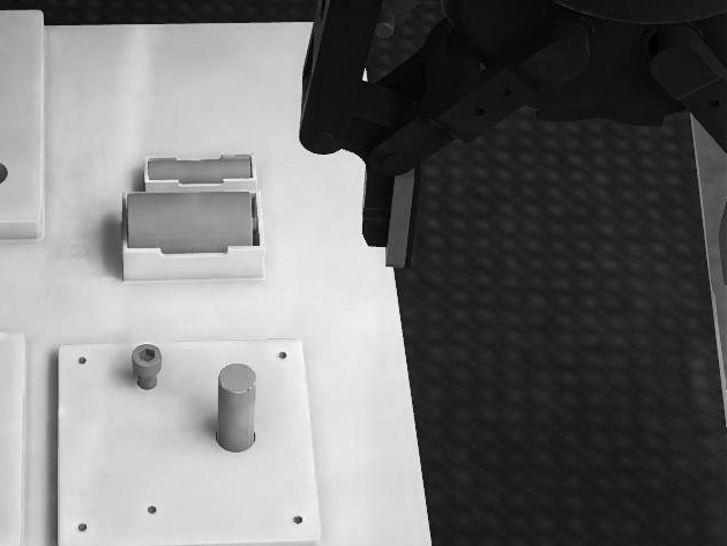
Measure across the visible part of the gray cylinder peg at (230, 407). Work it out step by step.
Physical size ≈ 1.6 cm
Opposite edges: (218, 407), (254, 408)
Size in the image = √((254 − 218)² + (408 − 407)²) = 36 px
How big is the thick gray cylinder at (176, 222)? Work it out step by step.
Physical size ≈ 5.9 cm
Opposite edges: (126, 222), (255, 222)
Size in the image = 255 − 126 = 129 px
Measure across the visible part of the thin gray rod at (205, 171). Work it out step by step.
Physical size ≈ 5.0 cm
Opposite edges: (147, 173), (251, 170)
Size in the image = √((251 − 147)² + (173 − 170)²) = 104 px
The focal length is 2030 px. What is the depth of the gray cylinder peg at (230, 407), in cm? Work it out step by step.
Depth = focal length × physical size / size in the image = 2030 × 1.6 / 36 = 90.2 cm
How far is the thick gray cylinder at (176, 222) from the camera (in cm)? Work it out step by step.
Depth = focal length × physical size / size in the image = 2030 × 5.9 / 129 = 92.8 cm
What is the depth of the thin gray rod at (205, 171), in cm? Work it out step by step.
Depth = focal length × physical size / size in the image = 2030 × 5.0 / 104 = 97.6 cm
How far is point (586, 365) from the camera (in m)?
0.937
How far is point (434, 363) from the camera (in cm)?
93.4
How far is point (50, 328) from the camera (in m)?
0.929
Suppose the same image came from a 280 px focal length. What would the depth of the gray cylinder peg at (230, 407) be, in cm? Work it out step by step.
Depth = focal length × physical size / size in the image = 280 × 1.6 / 36 = 12.4 cm
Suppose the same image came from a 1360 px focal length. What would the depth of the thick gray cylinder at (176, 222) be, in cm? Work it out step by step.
Depth = focal length × physical size / size in the image = 1360 × 5.9 / 129 = 62.2 cm
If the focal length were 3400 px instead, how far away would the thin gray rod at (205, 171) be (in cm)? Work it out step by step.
Depth = focal length × physical size / size in the image = 3400 × 5.0 / 104 = 163.5 cm
